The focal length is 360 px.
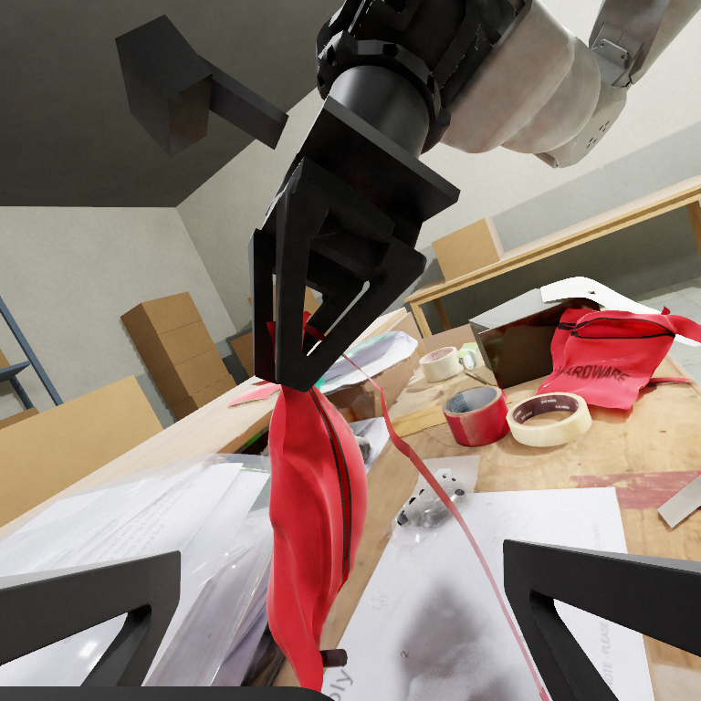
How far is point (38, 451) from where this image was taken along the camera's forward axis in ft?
2.371

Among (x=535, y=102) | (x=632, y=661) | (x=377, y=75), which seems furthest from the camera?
(x=535, y=102)

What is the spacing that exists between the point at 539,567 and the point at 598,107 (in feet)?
1.753

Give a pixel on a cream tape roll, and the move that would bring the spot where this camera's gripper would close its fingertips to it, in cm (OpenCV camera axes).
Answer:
(434, 372), offset (18.9, -1.1, 70.5)

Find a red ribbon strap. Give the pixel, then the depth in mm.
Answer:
(422, 465), 190 mm

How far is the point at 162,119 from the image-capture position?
0.149m

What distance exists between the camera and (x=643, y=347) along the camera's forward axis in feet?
1.535

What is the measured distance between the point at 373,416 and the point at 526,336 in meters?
0.314

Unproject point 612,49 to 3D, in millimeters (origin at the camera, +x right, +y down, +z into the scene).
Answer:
(318, -366, 438)

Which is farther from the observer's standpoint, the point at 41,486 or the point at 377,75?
the point at 41,486

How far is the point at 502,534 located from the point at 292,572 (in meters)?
0.266

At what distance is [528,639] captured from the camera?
3.36 inches

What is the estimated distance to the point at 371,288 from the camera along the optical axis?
16.2 cm

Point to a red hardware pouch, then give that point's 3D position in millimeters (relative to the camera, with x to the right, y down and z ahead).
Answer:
(588, 371), at (327, 30, 495)

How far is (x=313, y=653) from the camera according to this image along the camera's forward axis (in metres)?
0.133

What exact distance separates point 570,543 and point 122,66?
1.364 feet

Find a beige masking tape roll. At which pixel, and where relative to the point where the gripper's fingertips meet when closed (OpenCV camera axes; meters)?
(574, 402), offset (0.292, 0.006, 0.366)

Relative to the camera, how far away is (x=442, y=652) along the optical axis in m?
0.262

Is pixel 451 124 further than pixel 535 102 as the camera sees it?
No

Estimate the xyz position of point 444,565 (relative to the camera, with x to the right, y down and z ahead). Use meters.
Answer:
(0.087, 0.199, 0.333)

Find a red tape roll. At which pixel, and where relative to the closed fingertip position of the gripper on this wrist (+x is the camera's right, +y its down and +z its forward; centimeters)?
[475,413], offset (16.9, 2.4, 38.3)

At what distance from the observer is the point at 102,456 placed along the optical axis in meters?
0.810
